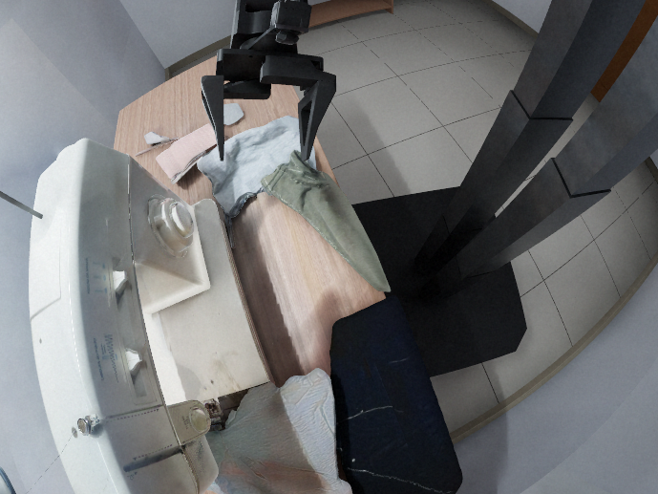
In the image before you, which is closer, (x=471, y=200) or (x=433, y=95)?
(x=471, y=200)

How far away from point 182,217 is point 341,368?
0.27 m

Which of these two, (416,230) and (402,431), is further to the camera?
(416,230)

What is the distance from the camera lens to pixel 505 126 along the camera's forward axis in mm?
284

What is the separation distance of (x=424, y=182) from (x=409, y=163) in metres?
0.12

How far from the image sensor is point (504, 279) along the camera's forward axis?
85.1 cm

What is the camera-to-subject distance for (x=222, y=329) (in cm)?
34.0

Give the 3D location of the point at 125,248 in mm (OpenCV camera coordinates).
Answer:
(-179, 1, 214)

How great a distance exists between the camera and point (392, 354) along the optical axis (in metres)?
0.35

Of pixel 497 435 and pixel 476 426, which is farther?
pixel 476 426

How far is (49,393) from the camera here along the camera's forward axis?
12.8 centimetres

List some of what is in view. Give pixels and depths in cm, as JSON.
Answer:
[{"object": "white sewing machine", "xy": [103, 226], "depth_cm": 20.0}, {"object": "pink textured slab", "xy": [170, 160], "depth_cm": 46.9}, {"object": "olive green garment", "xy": [309, 197], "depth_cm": 42.5}]

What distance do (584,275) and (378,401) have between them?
53.64 inches

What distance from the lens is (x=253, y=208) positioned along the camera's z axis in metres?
0.46

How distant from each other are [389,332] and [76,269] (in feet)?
1.13

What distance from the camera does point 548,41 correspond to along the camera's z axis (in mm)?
164

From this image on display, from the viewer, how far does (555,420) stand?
58.4cm

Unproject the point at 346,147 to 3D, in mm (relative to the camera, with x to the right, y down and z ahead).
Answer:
(84, -479, 1354)
